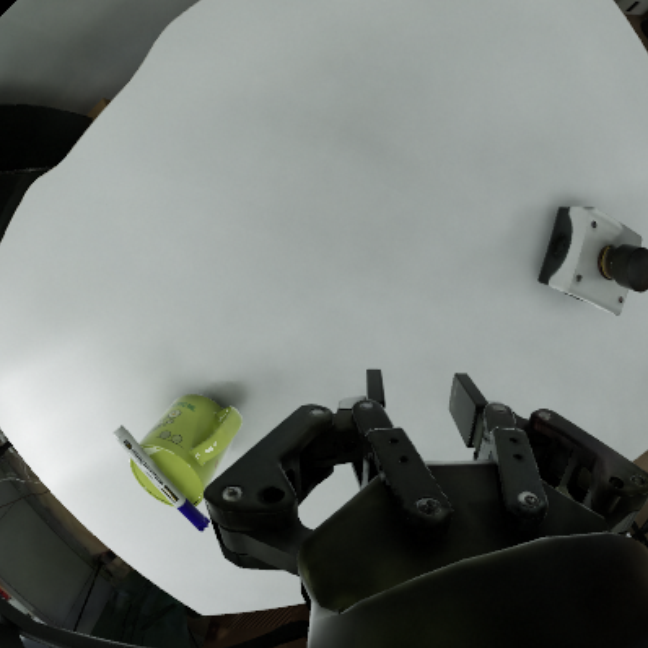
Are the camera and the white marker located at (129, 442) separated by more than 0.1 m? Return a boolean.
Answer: true
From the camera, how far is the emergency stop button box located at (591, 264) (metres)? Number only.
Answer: 0.216
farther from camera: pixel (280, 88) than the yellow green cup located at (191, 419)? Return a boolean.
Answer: false
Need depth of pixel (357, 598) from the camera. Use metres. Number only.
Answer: 0.048
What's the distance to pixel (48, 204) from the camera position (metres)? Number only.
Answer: 0.304
